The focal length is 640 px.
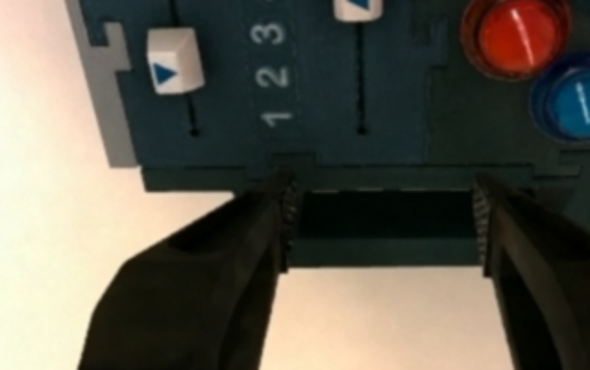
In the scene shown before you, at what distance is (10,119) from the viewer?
0.322 meters

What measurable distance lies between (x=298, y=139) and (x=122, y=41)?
6.3 cm

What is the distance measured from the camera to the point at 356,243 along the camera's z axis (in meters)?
0.241

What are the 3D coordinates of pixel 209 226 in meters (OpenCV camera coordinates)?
(-0.019, 0.009, 0.151)

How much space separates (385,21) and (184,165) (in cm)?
8.7

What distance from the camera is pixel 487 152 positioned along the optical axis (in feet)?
0.694

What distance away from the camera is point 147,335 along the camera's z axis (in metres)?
0.116

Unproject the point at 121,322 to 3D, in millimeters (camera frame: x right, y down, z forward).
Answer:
(-30, 23, 118)

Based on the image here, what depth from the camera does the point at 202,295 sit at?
0.393ft

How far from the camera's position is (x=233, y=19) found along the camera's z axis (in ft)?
0.635

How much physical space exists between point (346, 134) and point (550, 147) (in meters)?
0.070

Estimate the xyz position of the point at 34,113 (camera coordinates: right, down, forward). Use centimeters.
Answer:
(-12.3, -3.5, 31.9)

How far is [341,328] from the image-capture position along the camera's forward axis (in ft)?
1.266

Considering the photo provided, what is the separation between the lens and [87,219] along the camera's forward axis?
35.5 cm

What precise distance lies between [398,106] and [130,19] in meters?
0.088

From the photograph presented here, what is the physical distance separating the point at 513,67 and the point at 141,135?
0.125m

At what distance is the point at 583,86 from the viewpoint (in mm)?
184

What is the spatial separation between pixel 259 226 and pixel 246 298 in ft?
0.080
